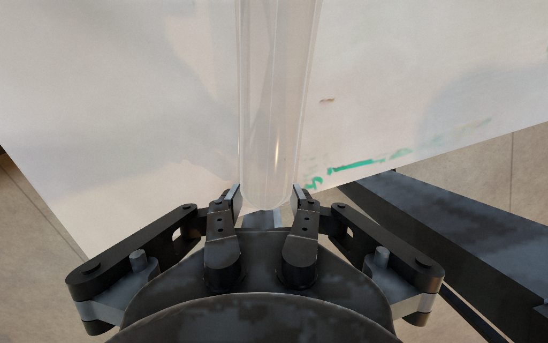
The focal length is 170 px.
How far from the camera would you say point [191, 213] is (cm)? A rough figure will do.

10cm.

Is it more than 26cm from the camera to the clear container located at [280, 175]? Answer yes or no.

no

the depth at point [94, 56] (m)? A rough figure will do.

Somewhere near 0.15m.

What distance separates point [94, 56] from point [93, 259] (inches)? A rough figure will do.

7in or so.

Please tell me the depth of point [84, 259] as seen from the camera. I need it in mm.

Roughly 1043mm from the viewpoint.

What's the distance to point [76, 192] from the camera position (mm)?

177mm from the camera.

